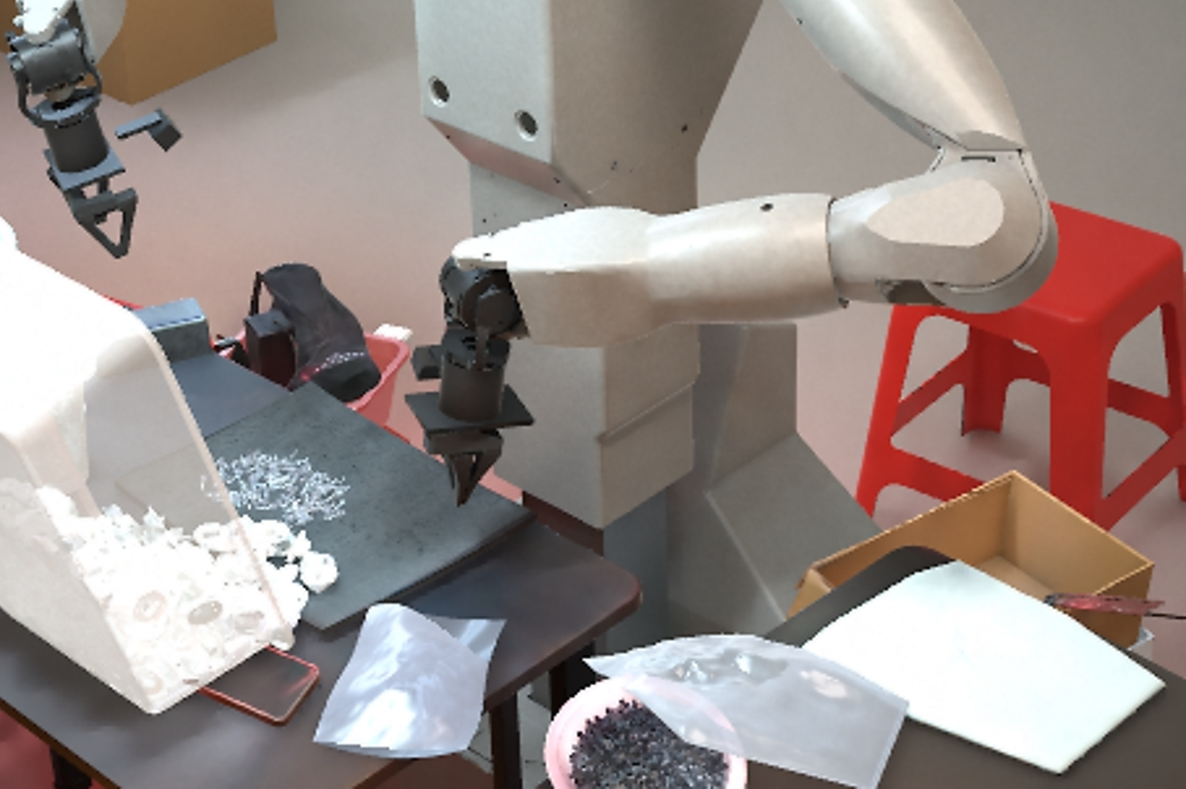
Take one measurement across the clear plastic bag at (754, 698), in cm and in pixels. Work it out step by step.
True size: about 26.2 cm
Edges: (598, 657), (895, 735)
Size in pixels = sqrt((895 - 598)^2 + (735 - 657)^2) = 307 px
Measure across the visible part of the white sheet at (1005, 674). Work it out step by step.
True size: about 24.6 cm
Edges: (862, 603), (1112, 728)
Size in pixels = sqrt((1112 - 862)^2 + (728 - 603)^2) = 280 px
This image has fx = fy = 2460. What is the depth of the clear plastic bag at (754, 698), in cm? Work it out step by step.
Depth = focal length * true size / size in pixels = 2460 * 26.2 / 307 = 209.9 cm
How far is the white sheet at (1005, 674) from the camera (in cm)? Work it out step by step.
Depth = focal length * true size / size in pixels = 2460 * 24.6 / 280 = 216.1 cm
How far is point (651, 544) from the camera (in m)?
2.73
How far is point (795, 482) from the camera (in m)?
2.85
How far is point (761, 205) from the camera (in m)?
2.05
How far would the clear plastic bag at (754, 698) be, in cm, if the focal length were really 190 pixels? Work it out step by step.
Depth = focal length * true size / size in pixels = 190 * 26.2 / 307 = 16.2 cm
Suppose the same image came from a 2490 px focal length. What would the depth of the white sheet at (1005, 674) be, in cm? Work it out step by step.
Depth = focal length * true size / size in pixels = 2490 * 24.6 / 280 = 218.8 cm
